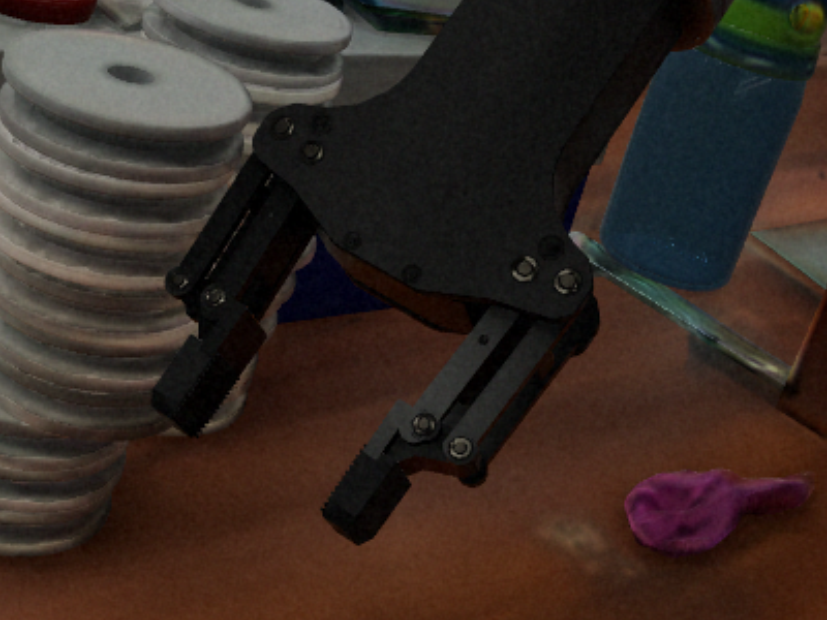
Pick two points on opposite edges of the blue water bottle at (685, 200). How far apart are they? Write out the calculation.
Actual size ≈ 11.2 cm
Endpoints: (655, 281), (736, 66)
Size in pixels = √((736 − 655)² + (281 − 66)²) = 230 px
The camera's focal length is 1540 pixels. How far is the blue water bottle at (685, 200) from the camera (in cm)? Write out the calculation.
Distance = focal length × actual size / size in pixels = 1540 × 11.2 / 230 = 75.0 cm
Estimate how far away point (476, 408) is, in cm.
33.5
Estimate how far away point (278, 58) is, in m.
0.50
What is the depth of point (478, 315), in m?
0.35
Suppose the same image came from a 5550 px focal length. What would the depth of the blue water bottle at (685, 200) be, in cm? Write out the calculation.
Distance = focal length × actual size / size in pixels = 5550 × 11.2 / 230 = 270.3 cm
